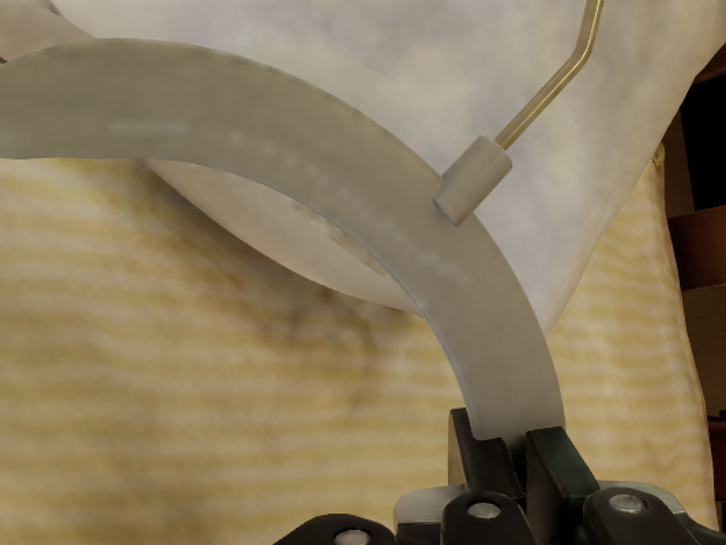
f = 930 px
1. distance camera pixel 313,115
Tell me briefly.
About 13.7 cm from the camera.
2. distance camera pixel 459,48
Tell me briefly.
About 18.2 cm from the camera.
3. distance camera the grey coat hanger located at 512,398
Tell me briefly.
About 15.3 cm from the camera.
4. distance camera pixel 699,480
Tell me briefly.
About 36.8 cm from the camera.
